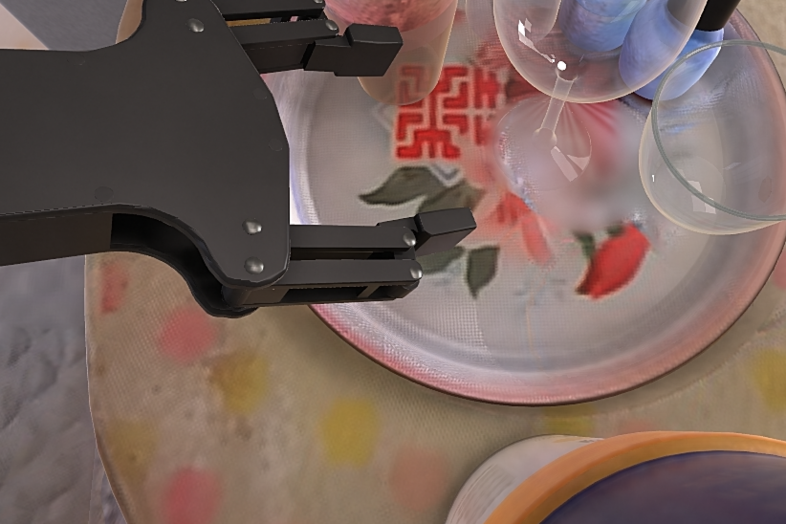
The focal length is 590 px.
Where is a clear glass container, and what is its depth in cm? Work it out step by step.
Location: (743, 106)
Opposite edges: (747, 40), (747, 232)
Apparent size = 232 - 40 = 192 px
True size ≈ 10.1 cm
Distance from the camera = focal length · true size / apparent size = 590 · 10.1 / 192 = 31.0 cm
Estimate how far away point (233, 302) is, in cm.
14.9
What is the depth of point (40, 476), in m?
0.58
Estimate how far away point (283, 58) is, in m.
0.18
